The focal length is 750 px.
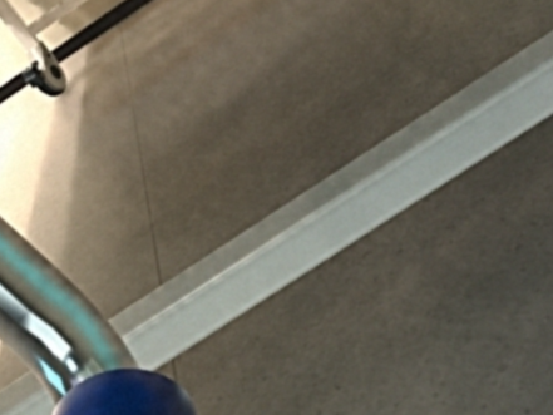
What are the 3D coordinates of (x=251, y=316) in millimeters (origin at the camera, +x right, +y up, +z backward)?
(-23, -96, -689)

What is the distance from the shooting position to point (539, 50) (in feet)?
1.291

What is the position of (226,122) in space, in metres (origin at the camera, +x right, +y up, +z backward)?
(-0.074, 0.127, -1.093)

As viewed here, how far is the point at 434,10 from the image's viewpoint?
987mm

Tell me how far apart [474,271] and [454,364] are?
0.278ft

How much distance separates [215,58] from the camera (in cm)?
137.6

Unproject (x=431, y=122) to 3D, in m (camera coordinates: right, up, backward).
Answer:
(0.082, 0.046, -0.399)

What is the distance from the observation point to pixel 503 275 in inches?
21.91

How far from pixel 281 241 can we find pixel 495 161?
0.333 m

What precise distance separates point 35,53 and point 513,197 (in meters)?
1.502

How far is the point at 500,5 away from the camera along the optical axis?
89.0cm

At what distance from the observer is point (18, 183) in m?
1.455

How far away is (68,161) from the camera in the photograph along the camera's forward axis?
138.5 cm

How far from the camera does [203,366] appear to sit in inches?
26.45

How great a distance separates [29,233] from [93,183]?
0.127m

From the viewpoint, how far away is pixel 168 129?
1209 mm
